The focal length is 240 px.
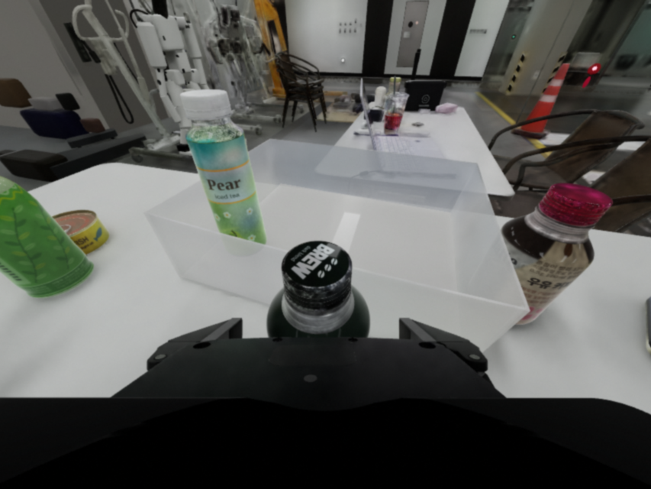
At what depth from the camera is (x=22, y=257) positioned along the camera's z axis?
0.233 meters

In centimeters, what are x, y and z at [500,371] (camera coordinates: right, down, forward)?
(15.3, 11.1, 20.7)

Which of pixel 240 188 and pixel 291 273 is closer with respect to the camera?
pixel 291 273

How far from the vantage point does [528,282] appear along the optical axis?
0.201 metres

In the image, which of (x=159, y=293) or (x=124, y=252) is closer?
(x=159, y=293)

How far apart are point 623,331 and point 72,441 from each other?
39.0 cm

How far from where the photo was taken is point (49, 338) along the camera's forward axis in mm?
232

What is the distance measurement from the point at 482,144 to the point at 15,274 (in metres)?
1.286

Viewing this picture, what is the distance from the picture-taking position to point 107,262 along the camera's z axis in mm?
311

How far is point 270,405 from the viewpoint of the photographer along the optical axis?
0.049 ft

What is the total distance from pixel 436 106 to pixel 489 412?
5.624 ft

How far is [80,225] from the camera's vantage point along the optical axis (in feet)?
1.064

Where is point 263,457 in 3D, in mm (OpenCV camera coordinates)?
(-3, 12, 13)

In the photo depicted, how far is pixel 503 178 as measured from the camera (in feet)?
2.416

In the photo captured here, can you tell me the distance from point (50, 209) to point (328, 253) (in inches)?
21.86

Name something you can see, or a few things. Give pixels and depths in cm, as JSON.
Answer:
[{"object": "green bottle", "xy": [33, 235], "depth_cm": 23.4}]

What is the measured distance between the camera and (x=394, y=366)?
59 mm

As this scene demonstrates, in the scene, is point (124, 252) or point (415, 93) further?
point (415, 93)
